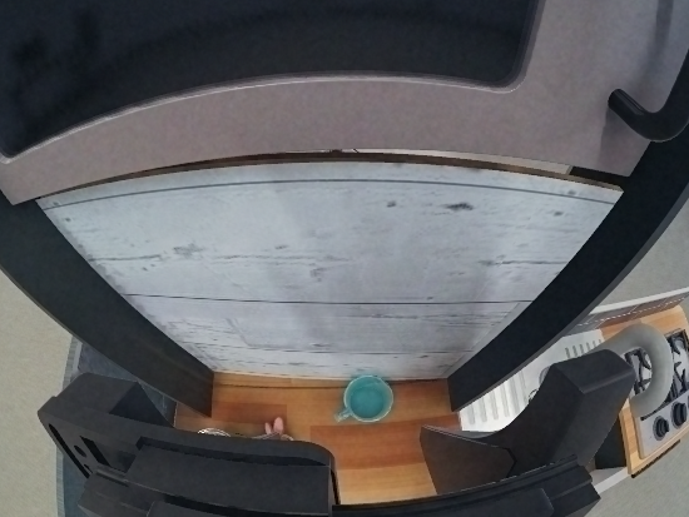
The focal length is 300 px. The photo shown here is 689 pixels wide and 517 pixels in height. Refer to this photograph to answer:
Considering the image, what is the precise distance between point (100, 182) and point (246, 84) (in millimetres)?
103

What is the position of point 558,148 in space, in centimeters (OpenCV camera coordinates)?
(8.1, -4.2, 8.9)

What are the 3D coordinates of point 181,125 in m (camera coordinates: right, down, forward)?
(-0.052, -0.042, 0.081)

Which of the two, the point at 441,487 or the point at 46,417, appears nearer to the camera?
the point at 46,417

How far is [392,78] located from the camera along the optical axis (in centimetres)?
7.5

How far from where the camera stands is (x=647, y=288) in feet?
3.381

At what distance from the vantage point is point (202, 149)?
0.089 metres

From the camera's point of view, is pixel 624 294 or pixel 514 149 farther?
pixel 624 294

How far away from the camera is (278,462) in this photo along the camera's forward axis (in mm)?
33

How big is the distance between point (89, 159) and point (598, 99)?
18.9cm

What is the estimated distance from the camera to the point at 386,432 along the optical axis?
13.38 inches

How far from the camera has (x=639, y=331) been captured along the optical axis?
0.655ft

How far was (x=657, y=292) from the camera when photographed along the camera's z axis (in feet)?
3.321

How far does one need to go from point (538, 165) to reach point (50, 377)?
2828 millimetres

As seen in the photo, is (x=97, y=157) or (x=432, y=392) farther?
(x=432, y=392)

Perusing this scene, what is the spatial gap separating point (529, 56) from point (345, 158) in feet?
0.247

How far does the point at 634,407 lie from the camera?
0.594ft
